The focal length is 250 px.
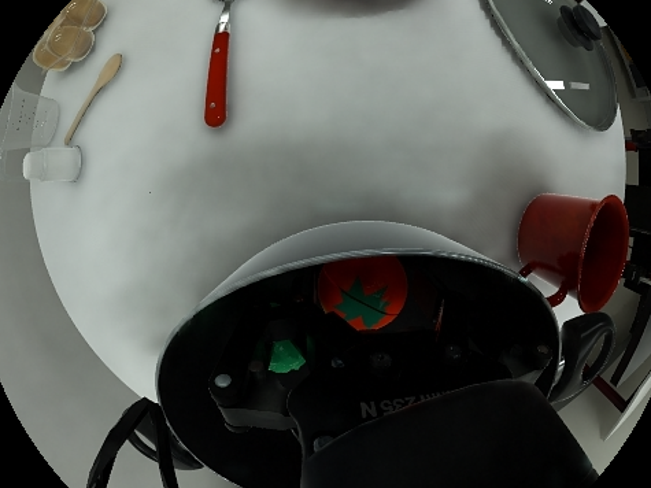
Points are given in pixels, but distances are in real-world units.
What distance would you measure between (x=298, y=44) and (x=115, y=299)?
0.314 meters

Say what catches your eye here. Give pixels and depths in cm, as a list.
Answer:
- red handled spoon (217, 78): 14.3 cm
- wooden spoon (111, 73): 14.3 cm
- red mug (551, 235): 12.7 cm
- white shaker (69, 158): 14.8 cm

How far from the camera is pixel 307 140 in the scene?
6.43 inches

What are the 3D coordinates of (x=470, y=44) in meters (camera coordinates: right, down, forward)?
(0.124, -0.173, 0.135)

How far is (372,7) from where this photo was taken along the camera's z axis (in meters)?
0.133

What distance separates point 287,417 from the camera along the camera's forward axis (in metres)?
0.063

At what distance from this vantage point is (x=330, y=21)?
0.453ft

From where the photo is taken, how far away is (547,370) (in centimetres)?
9.1

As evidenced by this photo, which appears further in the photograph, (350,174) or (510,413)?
(350,174)

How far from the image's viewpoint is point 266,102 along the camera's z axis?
0.157 m

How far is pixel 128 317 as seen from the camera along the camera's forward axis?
0.208 m

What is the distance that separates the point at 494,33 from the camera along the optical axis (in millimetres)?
128

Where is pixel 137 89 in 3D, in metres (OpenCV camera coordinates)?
(-0.179, -0.147, 0.152)

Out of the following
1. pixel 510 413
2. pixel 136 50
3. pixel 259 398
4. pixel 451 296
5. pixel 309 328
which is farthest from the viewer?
pixel 136 50

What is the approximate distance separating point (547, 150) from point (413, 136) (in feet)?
0.479

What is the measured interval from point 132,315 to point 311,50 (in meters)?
0.313

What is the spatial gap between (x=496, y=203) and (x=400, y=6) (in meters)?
0.189

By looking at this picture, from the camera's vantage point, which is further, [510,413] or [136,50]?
[136,50]
